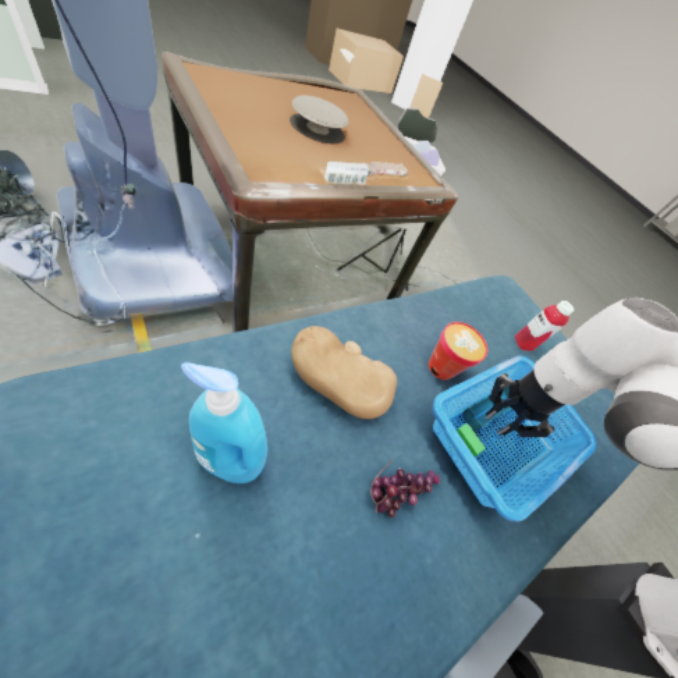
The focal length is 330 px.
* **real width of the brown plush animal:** 131 mm.
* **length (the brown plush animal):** 239 mm.
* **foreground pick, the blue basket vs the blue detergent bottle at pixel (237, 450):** The blue detergent bottle.
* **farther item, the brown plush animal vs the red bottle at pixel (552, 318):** The red bottle.
